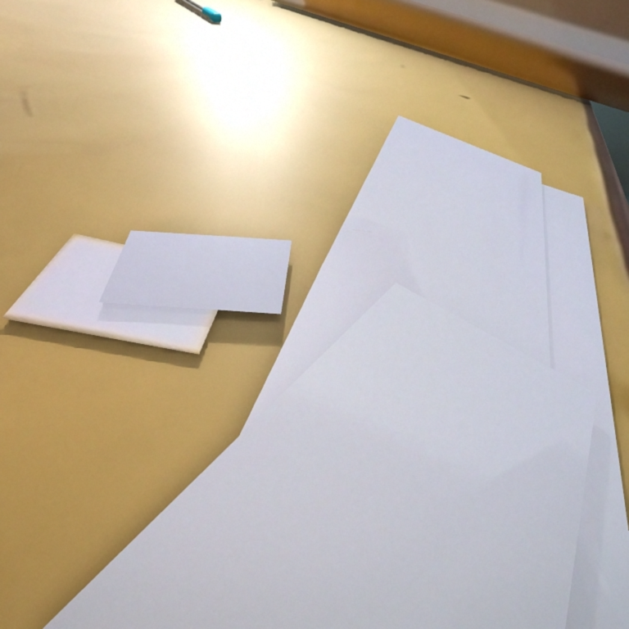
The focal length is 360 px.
Would you say the surface at (163, 608) lies more than 0.083 m from where the camera is? Write 1 for yes and 0 for no.
0
I'd like the distance from the camera to the surface at (586, 348). Answer in m.
0.131 m
How much distance separates the camera from the surface at (345, 269)? Answer in m.
0.133 m
Need the closer of the surface at (264, 405) and the surface at (417, 25) to the camera.
the surface at (264, 405)
How far is the surface at (550, 323) to the surface at (345, 269)? Answer in m.
0.082 m
